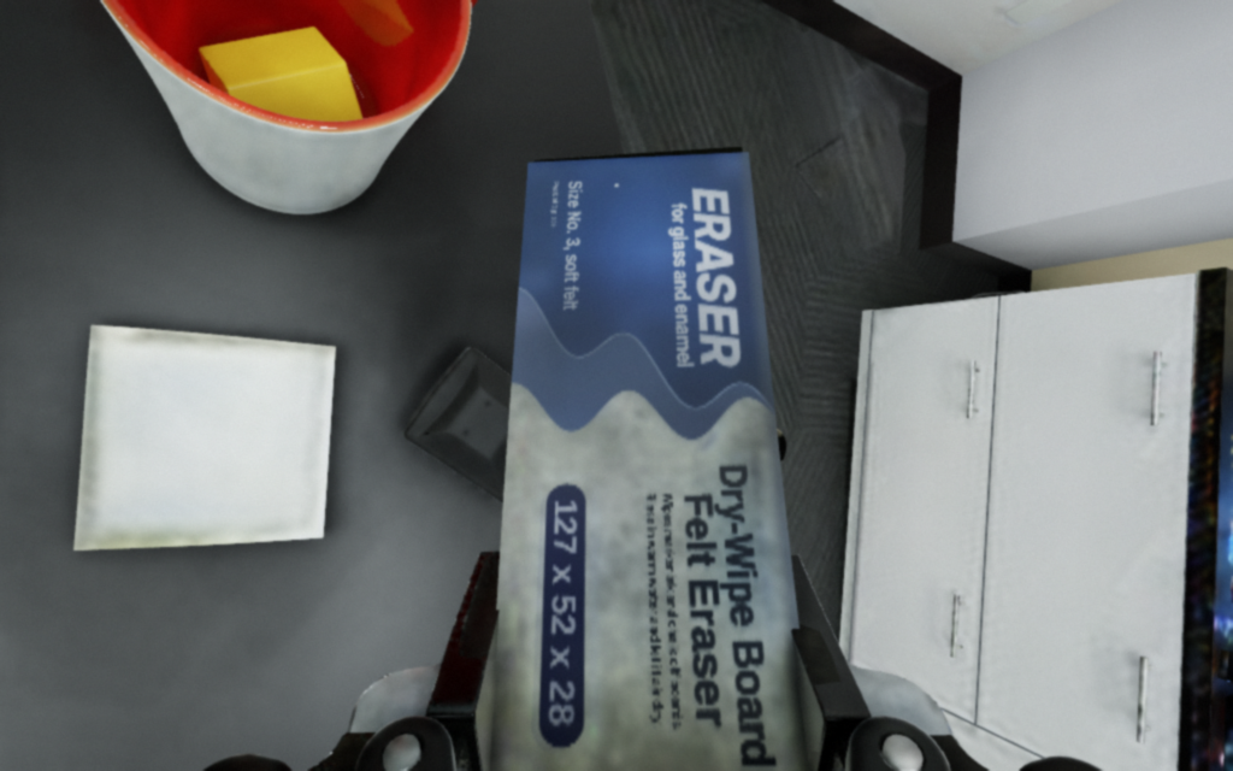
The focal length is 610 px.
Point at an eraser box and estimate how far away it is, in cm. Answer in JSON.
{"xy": [677, 430], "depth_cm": 11.5}
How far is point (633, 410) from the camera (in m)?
0.117
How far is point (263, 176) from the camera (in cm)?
20.0
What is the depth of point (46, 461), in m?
0.209
